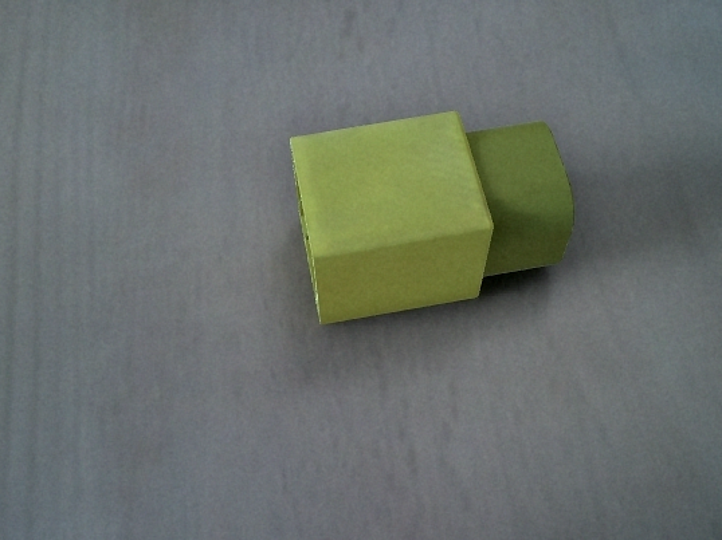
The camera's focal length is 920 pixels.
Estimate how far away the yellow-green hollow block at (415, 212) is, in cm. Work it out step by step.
True span: about 5.6 cm
Endpoints: (302, 231), (571, 186)
Span in the image = sqrt((571 - 302)^2 + (231 - 186)^2) = 273 px
Depth = focal length * true span / span in the image = 920 * 5.6 / 273 = 18.9 cm
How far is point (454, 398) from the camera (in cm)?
19.9
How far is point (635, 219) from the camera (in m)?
0.219
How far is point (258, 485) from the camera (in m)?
0.192
